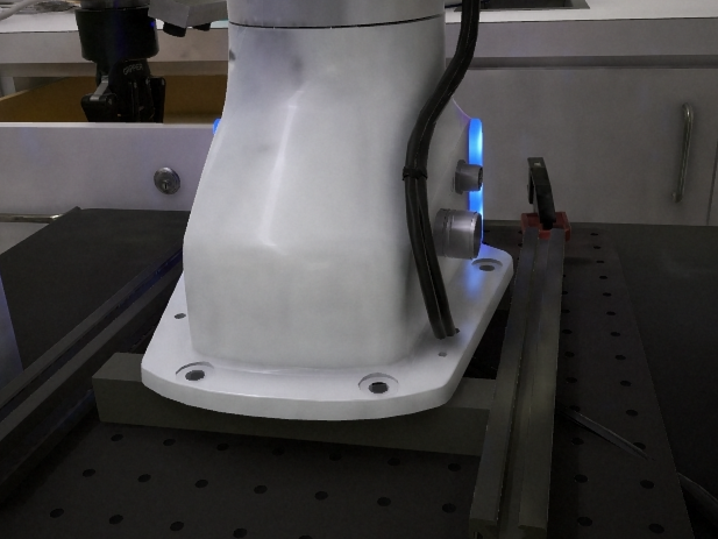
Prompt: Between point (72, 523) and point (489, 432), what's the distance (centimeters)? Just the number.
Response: 16.6

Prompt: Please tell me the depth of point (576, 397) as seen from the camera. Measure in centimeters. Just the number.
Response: 37.2

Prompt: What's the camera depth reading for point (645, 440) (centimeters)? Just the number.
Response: 34.0

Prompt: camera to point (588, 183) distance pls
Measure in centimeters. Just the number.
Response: 91.6

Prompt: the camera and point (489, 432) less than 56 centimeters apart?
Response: Yes.

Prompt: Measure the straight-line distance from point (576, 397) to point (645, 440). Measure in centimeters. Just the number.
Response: 4.1

